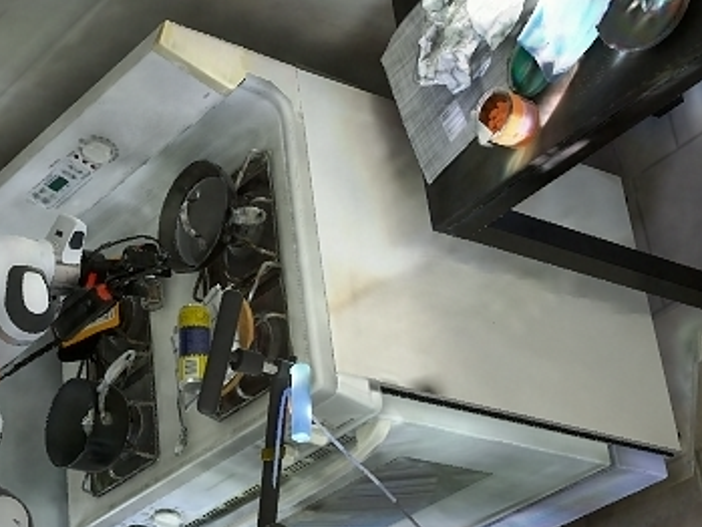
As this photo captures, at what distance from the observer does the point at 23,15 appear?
303.2 centimetres

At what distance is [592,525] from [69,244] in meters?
1.303

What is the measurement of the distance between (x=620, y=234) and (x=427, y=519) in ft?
2.314

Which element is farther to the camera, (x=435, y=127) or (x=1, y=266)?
(x=435, y=127)

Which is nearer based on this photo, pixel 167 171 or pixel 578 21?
pixel 578 21

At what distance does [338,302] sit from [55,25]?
0.753m

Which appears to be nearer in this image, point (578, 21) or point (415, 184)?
point (578, 21)

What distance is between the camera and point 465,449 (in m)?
2.956

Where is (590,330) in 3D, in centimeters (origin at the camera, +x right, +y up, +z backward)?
(45.6, -12.8, -323.2)

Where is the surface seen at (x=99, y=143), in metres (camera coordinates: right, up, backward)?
(-0.439, 0.209, -2.991)

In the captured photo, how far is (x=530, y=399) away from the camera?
9.919ft

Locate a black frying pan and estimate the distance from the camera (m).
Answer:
(246,218), 2.780 m

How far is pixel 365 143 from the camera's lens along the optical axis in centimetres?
303.4

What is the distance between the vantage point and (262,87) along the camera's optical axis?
2.924 meters

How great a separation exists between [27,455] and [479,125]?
1147 mm

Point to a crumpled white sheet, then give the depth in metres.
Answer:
[477, 1], 2.806 metres

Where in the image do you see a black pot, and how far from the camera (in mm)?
(113,407), 3038 mm

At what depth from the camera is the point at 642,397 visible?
324.9 cm

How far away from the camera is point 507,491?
317.7 cm

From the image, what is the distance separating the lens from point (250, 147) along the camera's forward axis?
3025 mm
